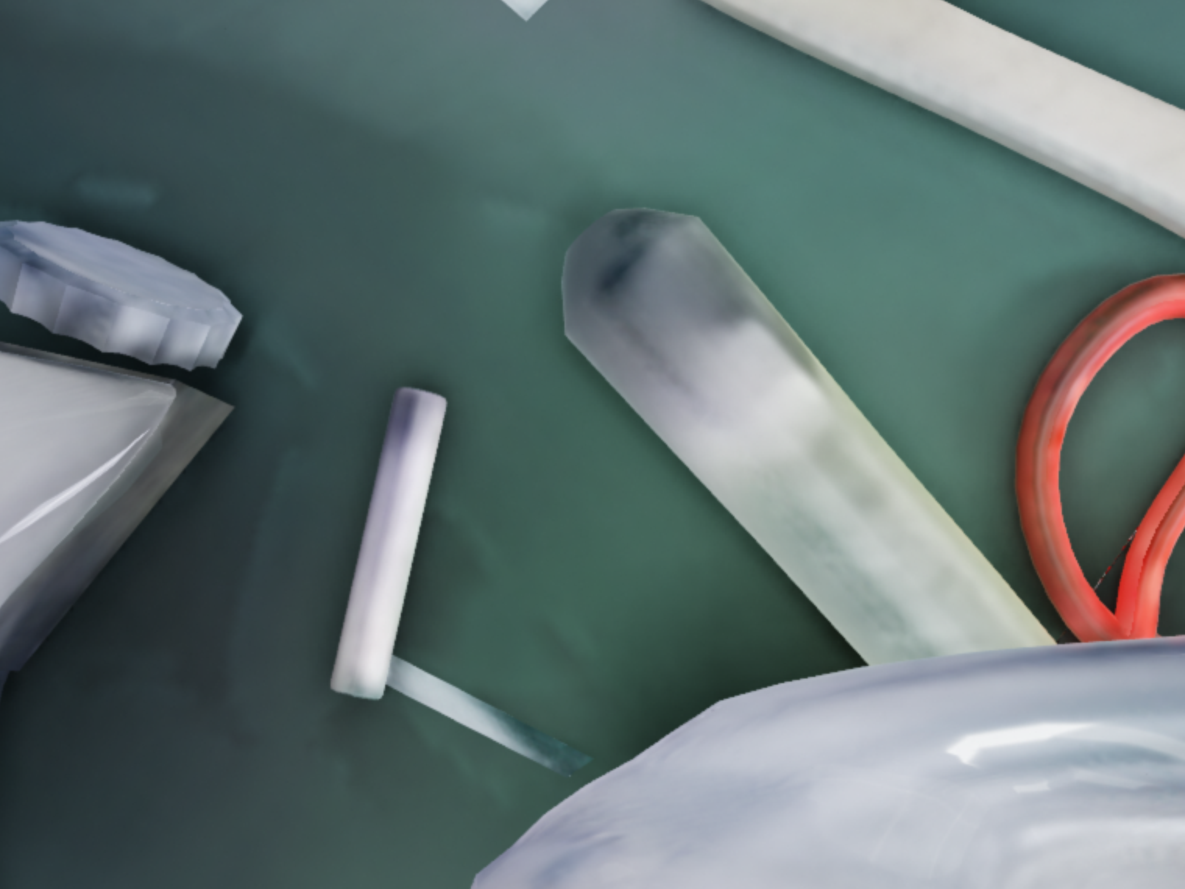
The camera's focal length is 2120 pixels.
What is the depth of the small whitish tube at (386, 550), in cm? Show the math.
Physical size ≈ 8.1 cm
Edges: (354, 696), (422, 390)
Apparent size = √((422 − 354)² + (696 − 390)²) = 313 px
Distance = focal length × physical size ÷ apparent size = 2120 × 8.1 ÷ 313 = 54.9 cm
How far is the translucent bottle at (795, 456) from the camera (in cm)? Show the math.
Physical size ≈ 4.1 cm
Edges: (730, 512), (856, 406)
Apparent size = √((856 − 730)² + (512 − 406)²) = 165 px
Distance = focal length × physical size ÷ apparent size = 2120 × 4.1 ÷ 165 = 52.7 cm
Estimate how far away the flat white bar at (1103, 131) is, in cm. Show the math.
Physical size ≈ 2.6 cm
Edges: (1080, 182), (1125, 86)
Apparent size = √((1125 − 1080)² + (182 − 86)²) = 106 px
Distance = focal length × physical size ÷ apparent size = 2120 × 2.6 ÷ 106 = 52.0 cm
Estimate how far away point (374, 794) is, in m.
0.559
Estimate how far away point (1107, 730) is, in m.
0.390
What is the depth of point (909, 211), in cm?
55.5
